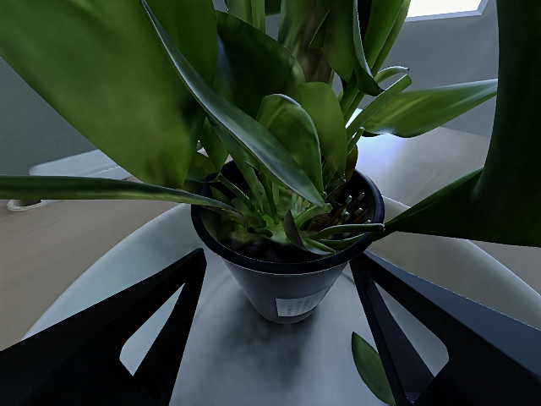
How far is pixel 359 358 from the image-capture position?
0.122 metres

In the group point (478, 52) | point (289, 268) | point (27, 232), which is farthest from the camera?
point (478, 52)

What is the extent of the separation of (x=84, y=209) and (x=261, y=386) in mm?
302

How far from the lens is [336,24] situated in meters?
0.060

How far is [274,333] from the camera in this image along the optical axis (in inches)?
5.36

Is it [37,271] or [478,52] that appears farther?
[478,52]

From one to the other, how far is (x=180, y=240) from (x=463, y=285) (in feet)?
0.765

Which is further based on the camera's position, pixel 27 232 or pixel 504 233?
pixel 27 232

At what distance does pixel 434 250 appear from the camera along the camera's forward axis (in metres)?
0.150

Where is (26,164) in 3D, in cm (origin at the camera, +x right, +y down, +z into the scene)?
(-33.2, -5.2, 25.2)

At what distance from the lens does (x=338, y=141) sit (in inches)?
2.71

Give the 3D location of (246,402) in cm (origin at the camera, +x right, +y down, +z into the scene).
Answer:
(-1.4, 11.9, 11.1)

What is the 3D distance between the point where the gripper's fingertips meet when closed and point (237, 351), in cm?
7.8

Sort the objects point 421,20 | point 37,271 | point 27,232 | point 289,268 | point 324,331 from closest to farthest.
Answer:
point 289,268, point 324,331, point 37,271, point 27,232, point 421,20

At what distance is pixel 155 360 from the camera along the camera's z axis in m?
0.079

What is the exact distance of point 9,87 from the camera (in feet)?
0.704

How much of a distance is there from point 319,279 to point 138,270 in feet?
0.498

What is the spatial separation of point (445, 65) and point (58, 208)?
0.901 metres

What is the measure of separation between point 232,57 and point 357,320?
0.587 feet

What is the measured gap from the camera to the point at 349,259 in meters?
0.065

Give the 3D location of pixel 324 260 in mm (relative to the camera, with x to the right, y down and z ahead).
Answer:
(19, 20, 65)

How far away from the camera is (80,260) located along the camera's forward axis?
0.192 meters

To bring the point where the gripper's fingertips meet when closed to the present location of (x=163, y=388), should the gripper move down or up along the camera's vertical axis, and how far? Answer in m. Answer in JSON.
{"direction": "down", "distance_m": 0.042}

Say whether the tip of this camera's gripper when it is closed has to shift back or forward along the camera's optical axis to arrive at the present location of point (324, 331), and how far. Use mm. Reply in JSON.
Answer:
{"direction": "forward", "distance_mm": 23}

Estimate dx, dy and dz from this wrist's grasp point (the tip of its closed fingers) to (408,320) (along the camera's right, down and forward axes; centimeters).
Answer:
(9.9, 5.6, 2.5)

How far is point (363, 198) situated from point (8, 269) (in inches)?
13.12

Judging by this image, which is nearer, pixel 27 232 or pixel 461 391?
pixel 461 391
